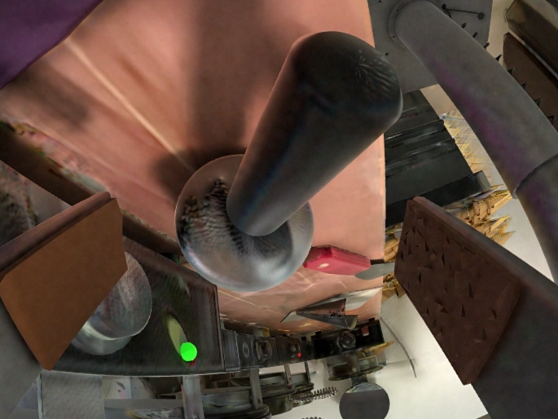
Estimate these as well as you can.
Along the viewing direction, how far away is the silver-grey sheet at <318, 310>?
It's roughly 497 mm from the lens.

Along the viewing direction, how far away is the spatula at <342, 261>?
It's roughly 284 mm from the lens.

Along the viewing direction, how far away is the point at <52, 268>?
It's roughly 49 mm from the lens.

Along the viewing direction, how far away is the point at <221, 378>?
It's roughly 856 mm from the lens.

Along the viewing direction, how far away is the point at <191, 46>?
It's roughly 92 mm from the lens.

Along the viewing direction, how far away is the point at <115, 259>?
It's roughly 78 mm from the lens.

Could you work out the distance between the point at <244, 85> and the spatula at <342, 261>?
~213 mm

